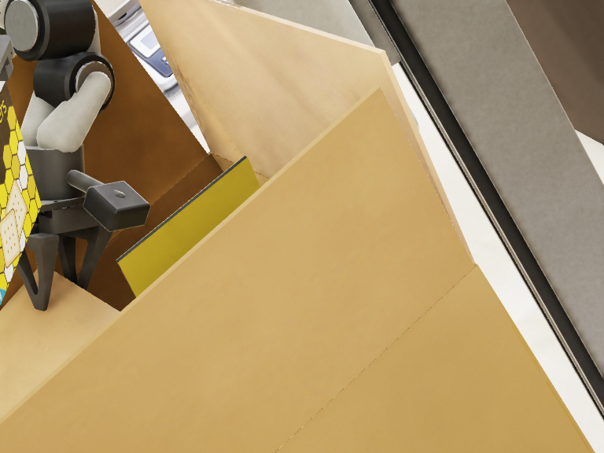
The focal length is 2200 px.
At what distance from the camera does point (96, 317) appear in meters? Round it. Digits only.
1.9

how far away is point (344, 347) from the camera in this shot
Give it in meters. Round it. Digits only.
1.7

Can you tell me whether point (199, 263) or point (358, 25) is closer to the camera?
point (199, 263)

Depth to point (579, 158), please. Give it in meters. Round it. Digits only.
2.2

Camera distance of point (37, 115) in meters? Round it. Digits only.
1.9

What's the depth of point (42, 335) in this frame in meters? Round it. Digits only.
1.9

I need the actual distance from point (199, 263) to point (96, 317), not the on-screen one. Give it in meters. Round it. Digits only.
0.4

